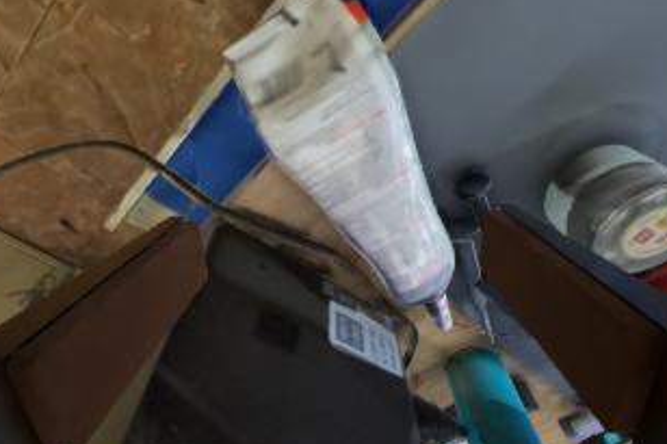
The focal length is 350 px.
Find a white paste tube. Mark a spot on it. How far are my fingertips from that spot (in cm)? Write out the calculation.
Where the fingertips would meet: at (342, 244), depth: about 8.4 cm
White paste tube: at (388, 213), depth: about 15.7 cm
Forward = object depth - fingertip depth = 15.7 - 8.4 = 7.3 cm
Right of the fingertips: about 1.9 cm
Down from the fingertips: about -1.1 cm
Total distance = sqrt(forward^2 + right^2 + down^2) = sqrt(7.3^2 + 1.9^2 + (-1.1)^2) = 7.6 cm
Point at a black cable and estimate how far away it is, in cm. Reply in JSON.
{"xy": [176, 178], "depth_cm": 18.0}
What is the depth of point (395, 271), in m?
0.16
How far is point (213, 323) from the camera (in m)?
0.13
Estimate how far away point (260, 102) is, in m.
0.16
